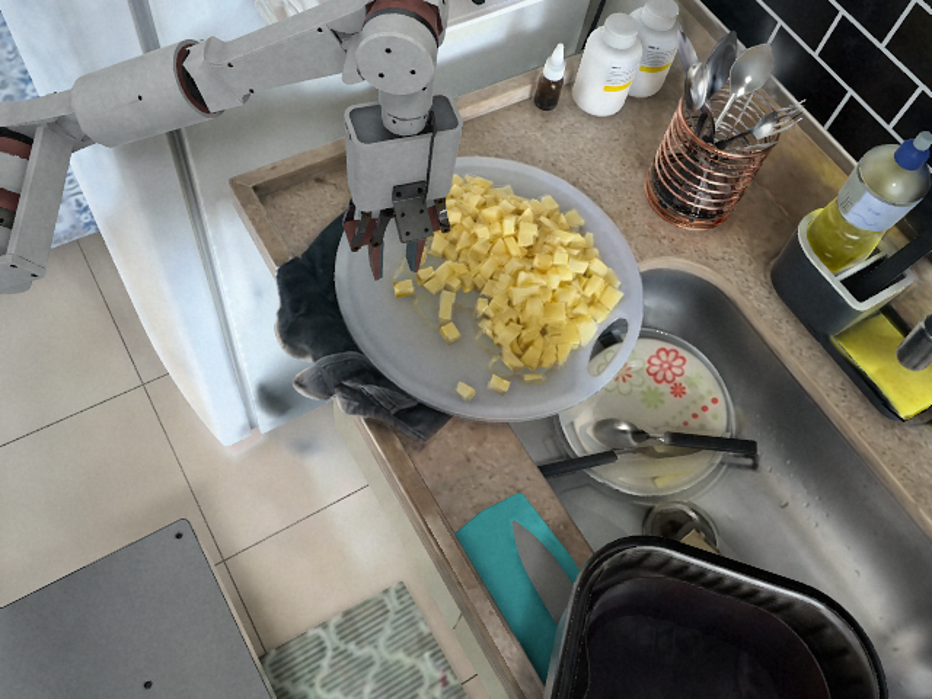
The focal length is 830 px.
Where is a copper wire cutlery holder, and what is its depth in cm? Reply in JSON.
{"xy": [651, 192], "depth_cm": 95.2}
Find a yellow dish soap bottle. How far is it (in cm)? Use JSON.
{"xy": [854, 232], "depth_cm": 82.0}
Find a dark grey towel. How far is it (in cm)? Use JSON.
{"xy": [300, 297], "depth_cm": 81.9}
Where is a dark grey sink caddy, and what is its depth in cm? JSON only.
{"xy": [804, 287], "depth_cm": 87.2}
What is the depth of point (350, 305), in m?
0.836
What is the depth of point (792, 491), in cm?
94.6
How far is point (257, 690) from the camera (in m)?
1.085
